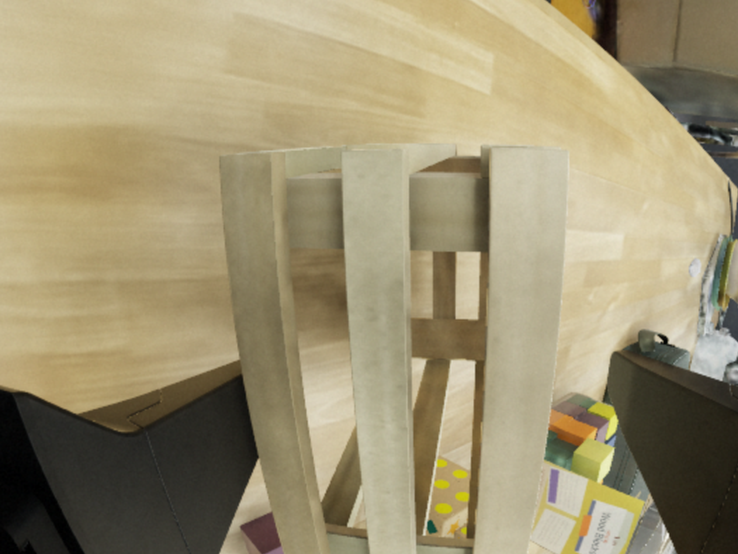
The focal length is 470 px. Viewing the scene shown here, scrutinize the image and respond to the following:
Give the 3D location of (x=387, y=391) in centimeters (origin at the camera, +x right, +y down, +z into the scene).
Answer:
(0.3, 2.1, 8.3)

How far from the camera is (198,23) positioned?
6.14 inches

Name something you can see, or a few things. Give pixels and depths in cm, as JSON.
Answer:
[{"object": "wooden crate", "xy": [387, 215], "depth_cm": 7.4}]

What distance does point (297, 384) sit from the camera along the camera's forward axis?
0.091 metres

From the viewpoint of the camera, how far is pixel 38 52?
122 mm

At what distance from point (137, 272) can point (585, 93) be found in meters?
0.360

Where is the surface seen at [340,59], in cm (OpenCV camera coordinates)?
(-1.5, -9.9, 20.0)

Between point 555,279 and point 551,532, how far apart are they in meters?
0.359

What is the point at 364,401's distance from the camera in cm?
8.5

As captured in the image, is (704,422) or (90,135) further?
(90,135)

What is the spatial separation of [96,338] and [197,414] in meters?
0.111

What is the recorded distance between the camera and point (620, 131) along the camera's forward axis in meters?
0.403

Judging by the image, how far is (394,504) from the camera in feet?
0.299

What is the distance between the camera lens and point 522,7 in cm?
27.2

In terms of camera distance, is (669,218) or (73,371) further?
(669,218)

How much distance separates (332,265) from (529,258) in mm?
157

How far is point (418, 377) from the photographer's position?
0.277 m

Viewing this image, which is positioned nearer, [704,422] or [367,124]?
[704,422]
